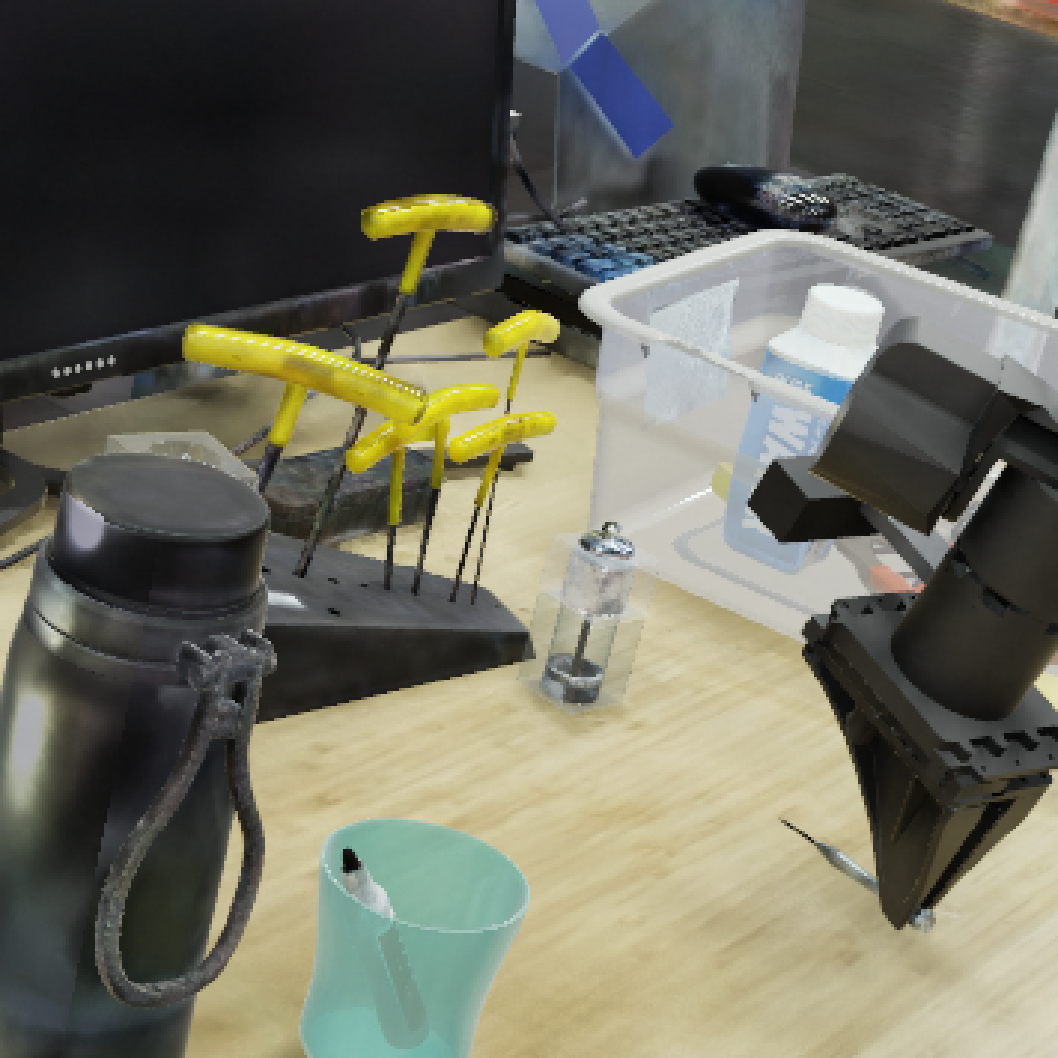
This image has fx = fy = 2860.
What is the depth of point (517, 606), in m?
1.448
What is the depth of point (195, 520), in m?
0.885
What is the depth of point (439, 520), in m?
1.532
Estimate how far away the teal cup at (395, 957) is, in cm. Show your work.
Physical size ≈ 6.5 cm
Edges: (316, 931), (489, 989)
Size in the image = sqrt((489 - 316)^2 + (989 - 931)^2) = 182 px
Depth = focal length * physical size / size in the image = 2860 * 6.5 / 182 = 102.1 cm
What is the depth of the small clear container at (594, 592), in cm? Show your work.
Physical size ≈ 9.3 cm
Edges: (565, 711), (613, 521)
Size in the image = sqrt((613 - 565)^2 + (711 - 521)^2) = 196 px
Depth = focal length * physical size / size in the image = 2860 * 9.3 / 196 = 135.7 cm
